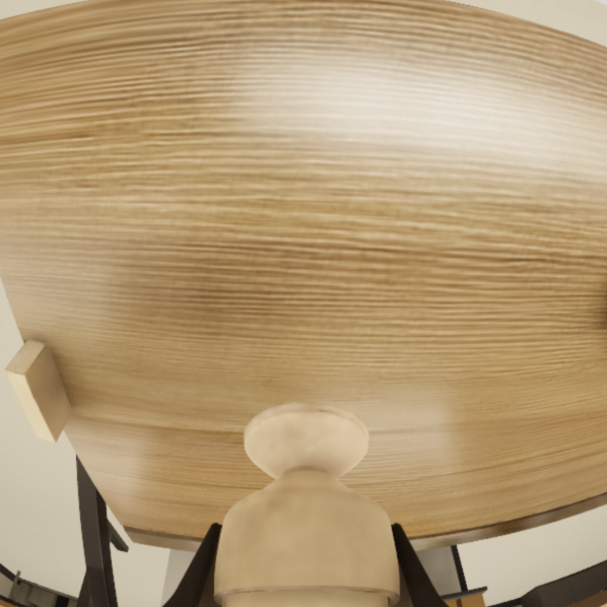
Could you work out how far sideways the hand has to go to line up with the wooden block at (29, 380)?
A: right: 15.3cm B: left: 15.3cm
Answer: B
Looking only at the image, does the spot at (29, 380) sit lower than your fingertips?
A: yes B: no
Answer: B
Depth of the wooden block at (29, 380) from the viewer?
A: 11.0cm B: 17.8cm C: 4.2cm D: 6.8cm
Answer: B
